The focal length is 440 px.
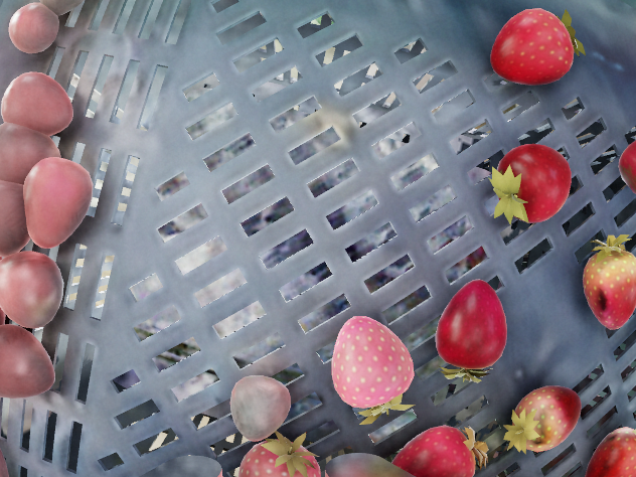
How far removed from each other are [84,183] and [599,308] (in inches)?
8.23

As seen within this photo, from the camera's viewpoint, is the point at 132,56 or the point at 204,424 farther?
the point at 204,424

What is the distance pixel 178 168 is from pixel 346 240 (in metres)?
0.070

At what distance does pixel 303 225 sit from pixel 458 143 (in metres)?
0.356

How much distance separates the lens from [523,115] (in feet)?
0.563

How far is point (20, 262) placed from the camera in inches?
5.37

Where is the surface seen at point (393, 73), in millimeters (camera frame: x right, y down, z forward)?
(32, -66, 167)

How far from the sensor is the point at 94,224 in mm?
158

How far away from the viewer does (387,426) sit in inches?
16.90

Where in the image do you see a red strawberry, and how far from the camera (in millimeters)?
(606, 465), 157 millimeters

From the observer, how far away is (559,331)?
0.176m

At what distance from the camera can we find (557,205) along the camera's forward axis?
5.71 inches

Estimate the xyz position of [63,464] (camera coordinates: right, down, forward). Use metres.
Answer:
(-0.111, 0.105, 0.157)

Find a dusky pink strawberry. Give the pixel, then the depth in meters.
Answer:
(28,367), 0.137 meters

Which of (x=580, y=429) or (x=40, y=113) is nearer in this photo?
(x=40, y=113)

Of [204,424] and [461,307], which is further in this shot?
[204,424]

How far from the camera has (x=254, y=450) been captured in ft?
0.489

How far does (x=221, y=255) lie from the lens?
0.537 feet

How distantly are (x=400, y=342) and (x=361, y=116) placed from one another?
35.2cm
